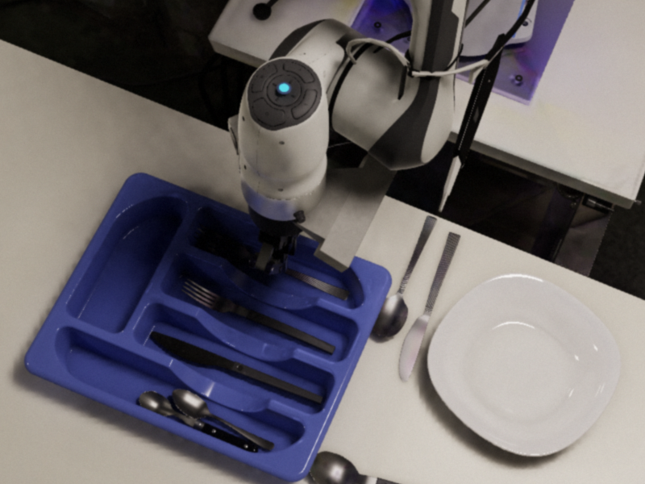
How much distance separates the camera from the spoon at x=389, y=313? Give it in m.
1.47
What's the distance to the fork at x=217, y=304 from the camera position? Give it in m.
1.47
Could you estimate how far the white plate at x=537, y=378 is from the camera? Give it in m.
1.44
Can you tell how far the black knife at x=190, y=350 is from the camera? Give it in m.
1.43
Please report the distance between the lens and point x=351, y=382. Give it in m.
1.43
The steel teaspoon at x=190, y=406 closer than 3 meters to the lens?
yes
